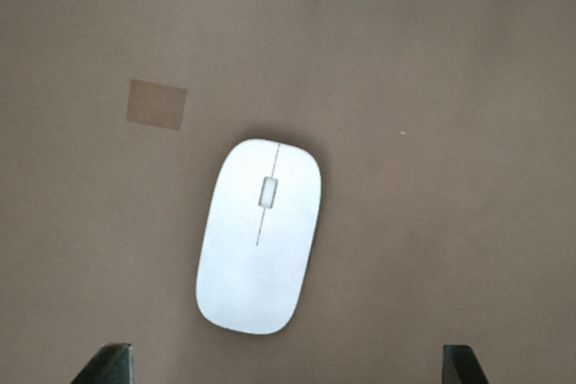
In this image, the depth of the white mouse located at (x=240, y=271) is roughly 29.0 centimeters.
From the image, the width of the white mouse located at (x=240, y=271) is estimated at 5.7 centimeters.
The overall length of the white mouse located at (x=240, y=271) works out to 11.0 centimeters.
